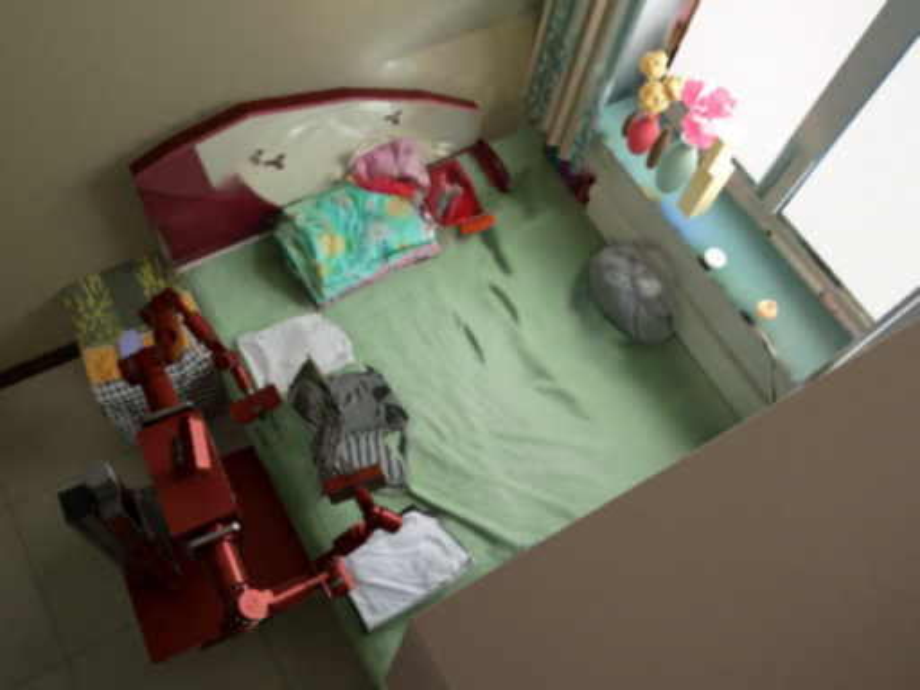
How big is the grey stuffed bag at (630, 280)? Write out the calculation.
True size ≈ 33.0 cm
Endpoints: (630, 247), (630, 337)
Size in pixels = 337 − 247 = 90 px
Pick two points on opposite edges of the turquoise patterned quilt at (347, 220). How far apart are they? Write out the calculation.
True size ≈ 34.3 cm
Endpoints: (329, 188), (376, 271)
Size in pixels = √((376 − 329)² + (271 − 188)²) = 95 px
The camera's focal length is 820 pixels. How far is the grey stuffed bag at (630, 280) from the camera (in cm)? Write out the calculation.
Distance = focal length × true size ÷ size in pixels = 820 × 33.0 ÷ 90 = 300.7 cm
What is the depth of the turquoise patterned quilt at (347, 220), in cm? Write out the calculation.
Distance = focal length × true size ÷ size in pixels = 820 × 34.3 ÷ 95 = 296.1 cm
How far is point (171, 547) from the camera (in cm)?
269.4
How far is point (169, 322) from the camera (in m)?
2.44
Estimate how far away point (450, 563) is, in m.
2.50
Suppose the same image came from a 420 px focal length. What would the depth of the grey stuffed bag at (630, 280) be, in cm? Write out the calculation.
Distance = focal length × true size ÷ size in pixels = 420 × 33.0 ÷ 90 = 154.0 cm
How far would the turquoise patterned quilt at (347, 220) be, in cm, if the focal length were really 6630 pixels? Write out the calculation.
Distance = focal length × true size ÷ size in pixels = 6630 × 34.3 ÷ 95 = 2393.8 cm
